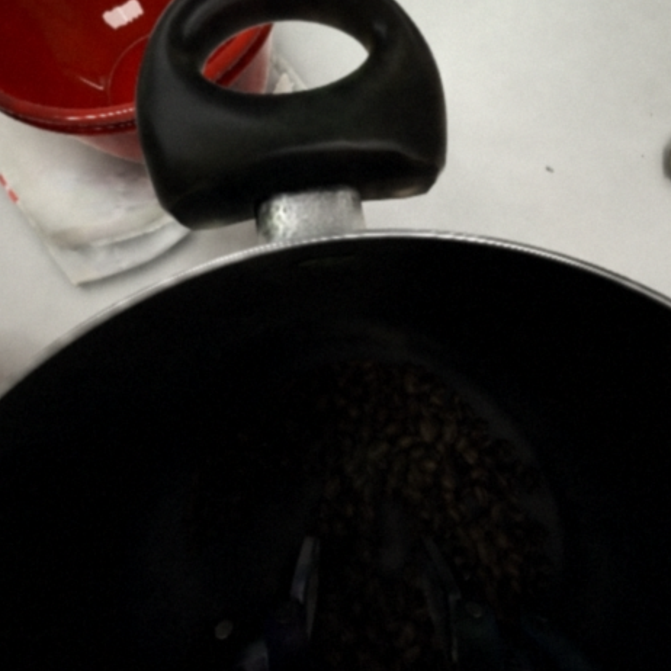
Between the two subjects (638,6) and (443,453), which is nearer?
(443,453)

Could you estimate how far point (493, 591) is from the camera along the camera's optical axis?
141mm

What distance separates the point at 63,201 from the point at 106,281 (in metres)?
0.047

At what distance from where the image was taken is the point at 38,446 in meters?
0.080

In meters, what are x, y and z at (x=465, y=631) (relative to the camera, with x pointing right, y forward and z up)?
(0.041, 0.086, -0.091)

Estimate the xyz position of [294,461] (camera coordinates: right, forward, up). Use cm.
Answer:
(-2.1, 15.0, -6.7)

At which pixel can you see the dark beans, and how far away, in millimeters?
(358,552), 145 millimeters

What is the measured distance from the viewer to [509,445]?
5.71 inches

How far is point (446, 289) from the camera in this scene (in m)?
0.089

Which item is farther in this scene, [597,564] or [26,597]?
[597,564]

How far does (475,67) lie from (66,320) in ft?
1.050

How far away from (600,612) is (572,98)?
0.303 meters

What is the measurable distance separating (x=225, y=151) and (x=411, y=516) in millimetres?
176

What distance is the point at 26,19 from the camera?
0.148 m

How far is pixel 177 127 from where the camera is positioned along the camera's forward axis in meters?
0.063

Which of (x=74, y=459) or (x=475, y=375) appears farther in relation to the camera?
(x=475, y=375)

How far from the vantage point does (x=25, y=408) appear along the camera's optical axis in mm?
68

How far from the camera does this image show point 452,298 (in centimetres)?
9.6
